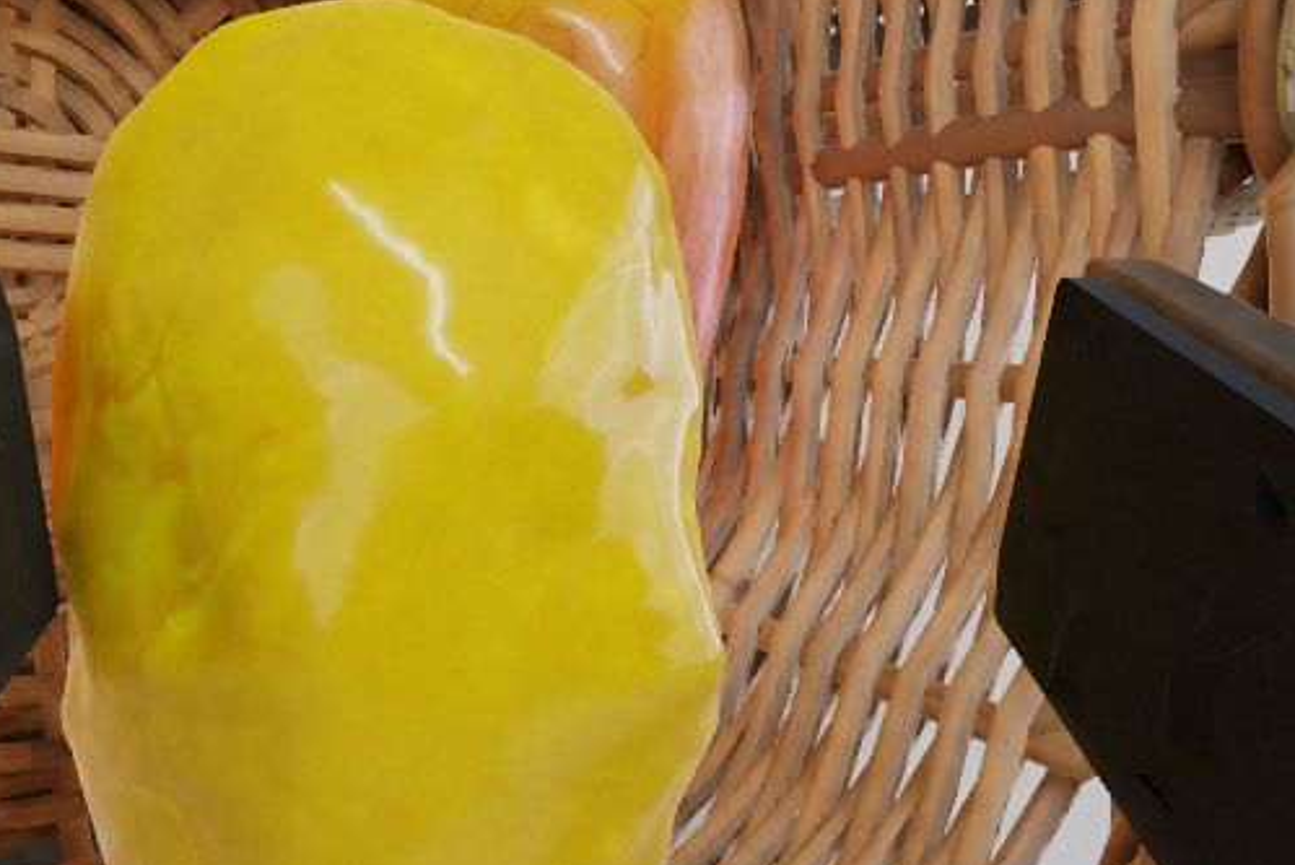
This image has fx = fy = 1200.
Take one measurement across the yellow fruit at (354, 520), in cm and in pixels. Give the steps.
Physical size ≈ 4.4 cm
Edges: (54, 540), (695, 499)
Apparent size = √((695 - 54)² + (540 - 499)²) = 642 px
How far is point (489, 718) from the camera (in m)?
0.075
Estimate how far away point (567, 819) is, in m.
0.080
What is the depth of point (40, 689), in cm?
14.8
